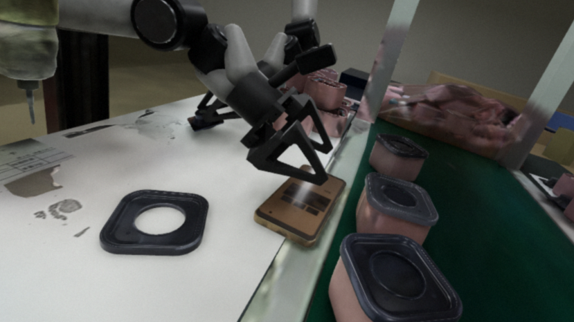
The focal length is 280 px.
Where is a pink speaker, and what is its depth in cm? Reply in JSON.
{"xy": [381, 300], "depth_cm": 21.2}
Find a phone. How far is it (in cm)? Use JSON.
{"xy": [310, 209], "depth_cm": 36.7}
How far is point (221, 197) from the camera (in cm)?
35.8
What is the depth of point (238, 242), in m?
0.298
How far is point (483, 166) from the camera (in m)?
0.789
